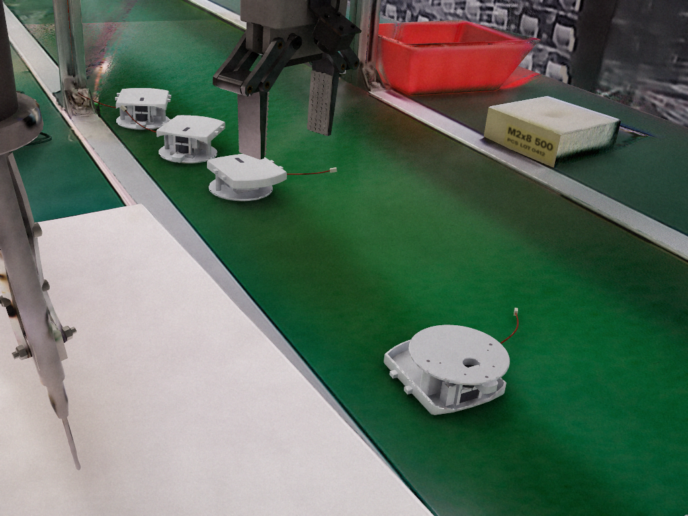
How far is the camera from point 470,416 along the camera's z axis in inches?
19.00

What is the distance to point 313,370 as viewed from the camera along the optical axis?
51.4cm

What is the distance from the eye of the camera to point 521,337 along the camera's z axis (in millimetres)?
571

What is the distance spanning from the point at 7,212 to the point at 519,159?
732 mm

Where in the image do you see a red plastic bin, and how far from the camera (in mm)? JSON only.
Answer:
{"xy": [461, 49], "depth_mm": 1168}

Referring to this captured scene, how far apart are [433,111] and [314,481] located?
777 millimetres

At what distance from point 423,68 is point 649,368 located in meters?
0.715

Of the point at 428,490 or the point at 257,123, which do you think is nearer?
the point at 428,490

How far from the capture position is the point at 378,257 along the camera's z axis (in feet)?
2.199

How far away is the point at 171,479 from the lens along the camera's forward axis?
1.336ft

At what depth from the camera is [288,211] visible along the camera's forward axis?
744 mm

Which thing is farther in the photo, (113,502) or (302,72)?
(302,72)

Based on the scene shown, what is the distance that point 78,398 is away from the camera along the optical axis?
1.511ft

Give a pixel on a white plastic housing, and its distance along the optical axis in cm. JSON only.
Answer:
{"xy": [243, 168], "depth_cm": 75.2}

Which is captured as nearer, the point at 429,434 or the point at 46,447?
the point at 46,447

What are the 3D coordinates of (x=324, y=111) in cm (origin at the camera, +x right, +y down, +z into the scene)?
(-1.7, -12.9, 66.7)

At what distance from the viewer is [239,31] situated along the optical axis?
148.5 cm

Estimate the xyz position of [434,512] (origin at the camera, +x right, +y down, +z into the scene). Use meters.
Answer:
(0.049, 0.138, 0.408)

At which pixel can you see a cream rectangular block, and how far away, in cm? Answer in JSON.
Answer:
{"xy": [531, 130], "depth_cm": 93.3}

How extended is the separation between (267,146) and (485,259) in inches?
13.51
